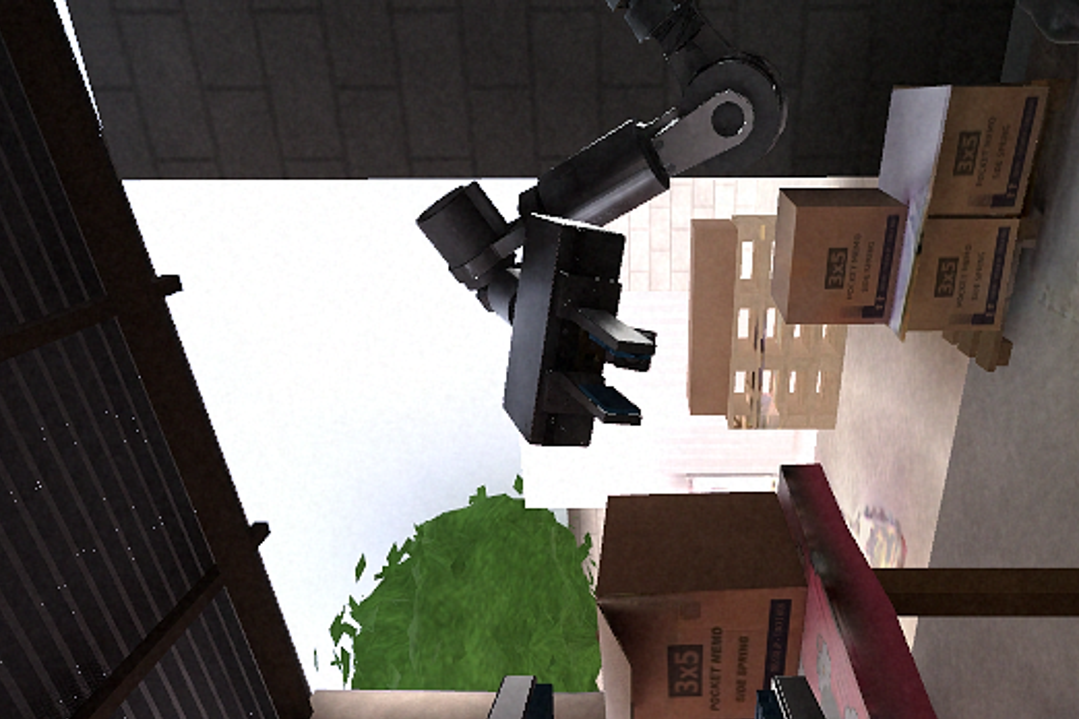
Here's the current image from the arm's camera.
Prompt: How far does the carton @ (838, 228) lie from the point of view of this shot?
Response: 190.6 centimeters.

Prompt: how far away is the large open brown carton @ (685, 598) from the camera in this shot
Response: 103.2 centimeters.

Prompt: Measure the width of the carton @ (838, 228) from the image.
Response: 36.9 centimeters.

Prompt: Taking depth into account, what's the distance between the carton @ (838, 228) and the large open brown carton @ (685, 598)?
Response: 126.7 centimeters.

